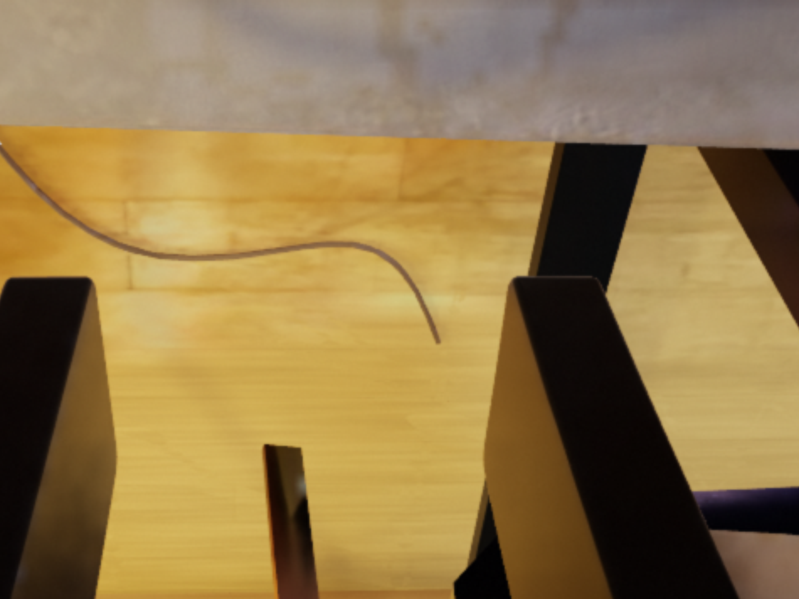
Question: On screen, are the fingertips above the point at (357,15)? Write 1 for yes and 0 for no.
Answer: 0.

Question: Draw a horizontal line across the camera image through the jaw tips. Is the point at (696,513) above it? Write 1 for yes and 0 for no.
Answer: 0.

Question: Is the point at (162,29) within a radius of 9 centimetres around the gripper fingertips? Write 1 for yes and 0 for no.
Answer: 0

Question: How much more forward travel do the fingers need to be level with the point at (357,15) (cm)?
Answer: About 11.8 centimetres.

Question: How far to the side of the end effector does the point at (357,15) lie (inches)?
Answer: Right by 0.5 inches.

